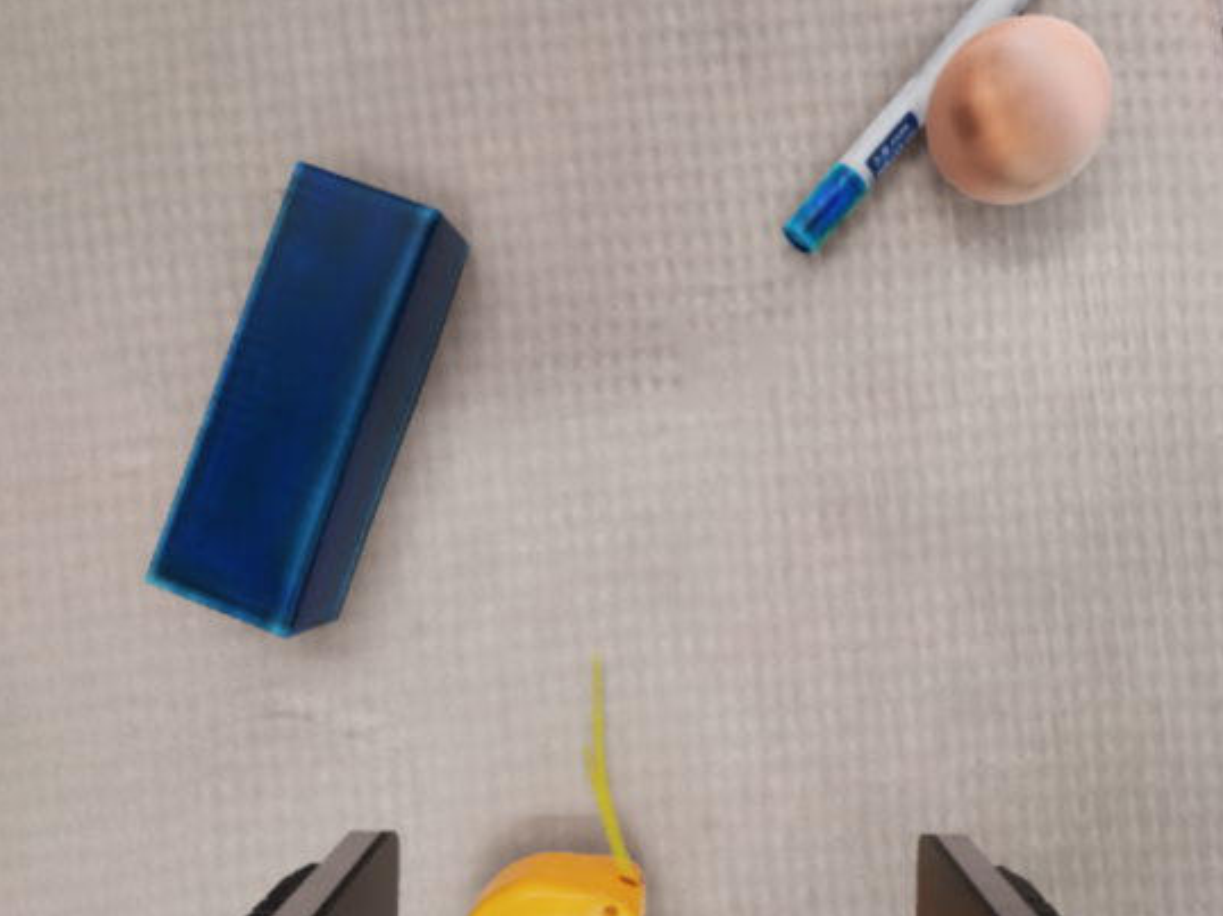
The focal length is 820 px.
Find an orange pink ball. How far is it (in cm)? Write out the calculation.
Location: (1003, 107)
Edge pixels: (957, 48), (1079, 170)
Size in the image = √((1079 − 957)² + (170 − 48)²) = 173 px
Real size ≈ 6.0 cm
Distance from the camera = focal length × real size ÷ size in the image = 820 × 6.0 ÷ 173 = 28.4 cm
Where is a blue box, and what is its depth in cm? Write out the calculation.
Location: (264, 494)
Edge pixels: (234, 618), (389, 193)
Size in the image = √((389 − 234)² + (618 − 193)²) = 452 px
Real size ≈ 15.4 cm
Distance from the camera = focal length × real size ÷ size in the image = 820 × 15.4 ÷ 452 = 27.9 cm
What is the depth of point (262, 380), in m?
0.280
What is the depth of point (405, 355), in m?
0.295
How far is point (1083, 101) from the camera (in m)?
0.267
